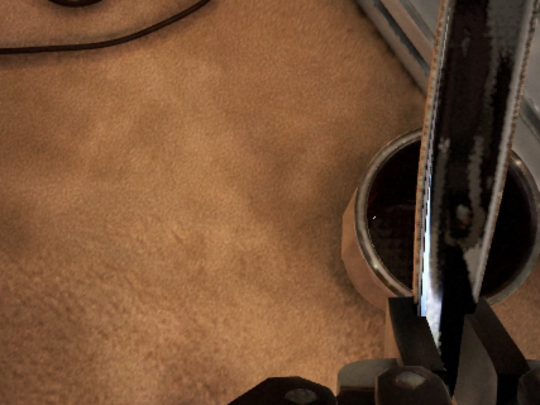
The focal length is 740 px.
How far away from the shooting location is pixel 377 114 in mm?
387

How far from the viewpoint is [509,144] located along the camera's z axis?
0.14 meters

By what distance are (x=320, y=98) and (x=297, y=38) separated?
0.04m

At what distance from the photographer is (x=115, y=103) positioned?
1.254 ft

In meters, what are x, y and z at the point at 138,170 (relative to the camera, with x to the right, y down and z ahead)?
(-0.066, -0.016, 0.374)

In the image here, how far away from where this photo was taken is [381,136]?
0.38 metres

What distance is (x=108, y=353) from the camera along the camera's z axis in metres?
0.35

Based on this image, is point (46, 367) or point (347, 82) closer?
point (46, 367)

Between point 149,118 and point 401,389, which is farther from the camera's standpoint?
point 149,118

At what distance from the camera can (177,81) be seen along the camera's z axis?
1.267 feet

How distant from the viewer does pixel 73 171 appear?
0.37 metres

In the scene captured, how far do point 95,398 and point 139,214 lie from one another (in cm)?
9.0

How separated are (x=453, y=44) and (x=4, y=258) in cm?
28.9

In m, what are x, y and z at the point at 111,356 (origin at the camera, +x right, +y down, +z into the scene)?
(-0.075, 0.073, 0.353)

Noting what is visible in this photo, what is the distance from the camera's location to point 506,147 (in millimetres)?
137

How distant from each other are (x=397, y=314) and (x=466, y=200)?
2.9 cm

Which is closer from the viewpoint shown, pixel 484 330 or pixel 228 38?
pixel 484 330
